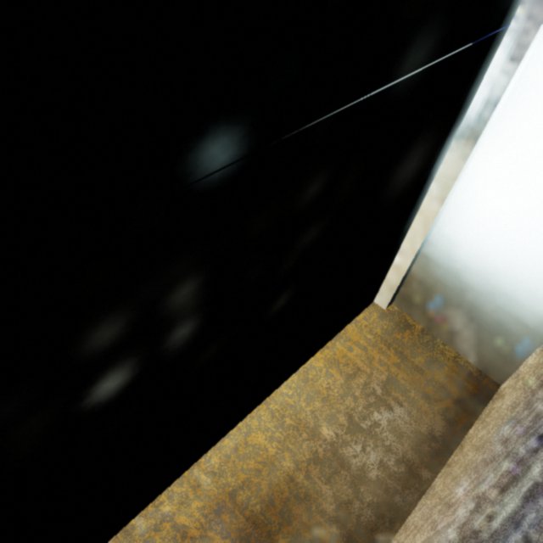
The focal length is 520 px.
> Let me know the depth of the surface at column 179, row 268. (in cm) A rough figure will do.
107 cm
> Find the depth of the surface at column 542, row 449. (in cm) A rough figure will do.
100 cm
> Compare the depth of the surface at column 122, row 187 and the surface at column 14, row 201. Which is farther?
the surface at column 122, row 187
